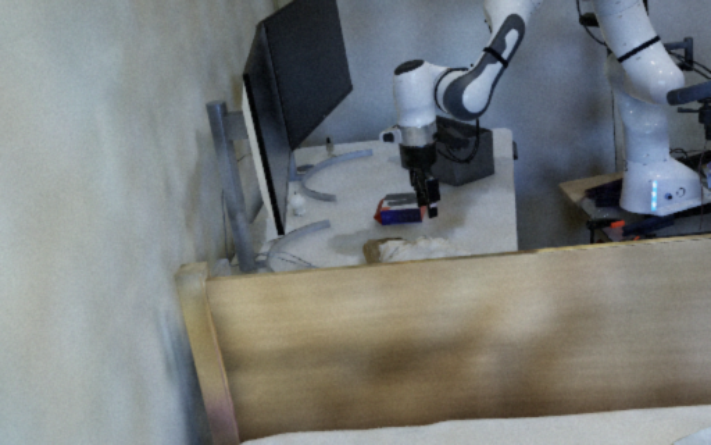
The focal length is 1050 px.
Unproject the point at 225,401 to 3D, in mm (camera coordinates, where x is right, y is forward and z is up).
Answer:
(-276, 2236, -379)

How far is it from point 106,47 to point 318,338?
71.8 cm

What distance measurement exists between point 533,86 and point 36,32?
2.156 m

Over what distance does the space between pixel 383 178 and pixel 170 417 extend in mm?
1178

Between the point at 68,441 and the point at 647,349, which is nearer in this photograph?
the point at 68,441

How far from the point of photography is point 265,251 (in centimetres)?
274.3

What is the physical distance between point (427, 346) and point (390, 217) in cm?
68.9

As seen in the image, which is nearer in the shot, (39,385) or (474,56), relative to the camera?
(39,385)

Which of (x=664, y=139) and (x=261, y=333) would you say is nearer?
(x=261, y=333)

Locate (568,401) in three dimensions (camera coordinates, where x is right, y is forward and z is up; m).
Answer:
(0.437, 2.157, -0.366)

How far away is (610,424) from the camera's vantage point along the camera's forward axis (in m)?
2.059

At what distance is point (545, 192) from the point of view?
3712 millimetres

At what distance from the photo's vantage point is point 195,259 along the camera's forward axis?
2.467 meters

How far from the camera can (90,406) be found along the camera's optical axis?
1.824m

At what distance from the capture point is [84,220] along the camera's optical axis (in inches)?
73.43

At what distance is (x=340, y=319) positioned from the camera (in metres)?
2.145

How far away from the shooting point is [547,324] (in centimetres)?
209.7

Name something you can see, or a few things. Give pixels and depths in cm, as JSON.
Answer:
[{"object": "monitor", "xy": [268, 128], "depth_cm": 236.9}]
